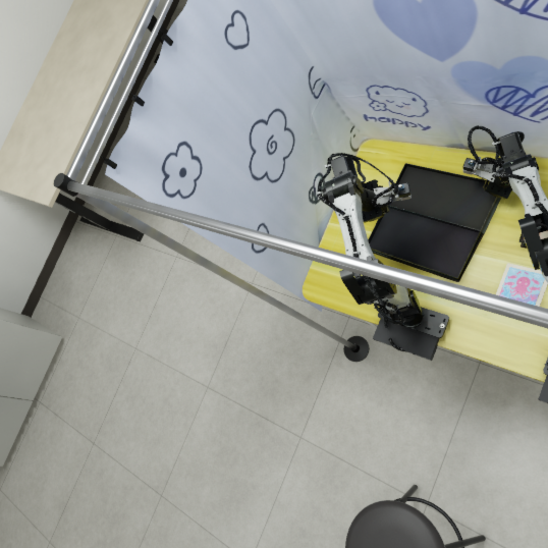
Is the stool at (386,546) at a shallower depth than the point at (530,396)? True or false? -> true
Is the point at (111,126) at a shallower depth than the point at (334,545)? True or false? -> true
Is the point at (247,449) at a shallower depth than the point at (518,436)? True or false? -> false
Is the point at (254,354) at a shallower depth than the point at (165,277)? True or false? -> true
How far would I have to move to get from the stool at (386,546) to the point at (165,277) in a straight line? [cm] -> 198 centimetres
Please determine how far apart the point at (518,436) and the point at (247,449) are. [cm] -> 119 centimetres
